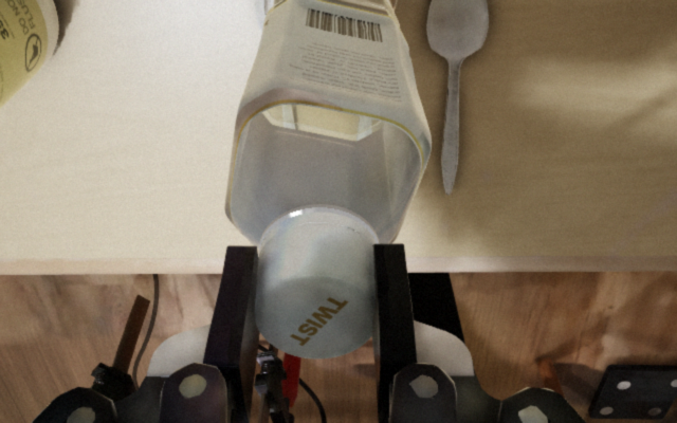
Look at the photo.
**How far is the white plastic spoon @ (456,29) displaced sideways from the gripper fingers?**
I'd say 73 millimetres to the right.

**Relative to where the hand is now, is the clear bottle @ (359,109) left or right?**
Right!

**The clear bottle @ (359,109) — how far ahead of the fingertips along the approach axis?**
37 millimetres.

